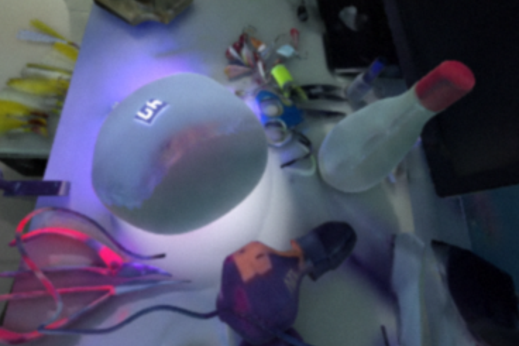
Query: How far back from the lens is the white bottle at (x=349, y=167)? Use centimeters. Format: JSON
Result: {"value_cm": 23.9}
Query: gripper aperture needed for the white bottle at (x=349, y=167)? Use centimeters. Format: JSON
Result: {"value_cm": 6.6}
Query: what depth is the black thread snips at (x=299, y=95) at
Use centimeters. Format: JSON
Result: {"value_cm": 33.7}
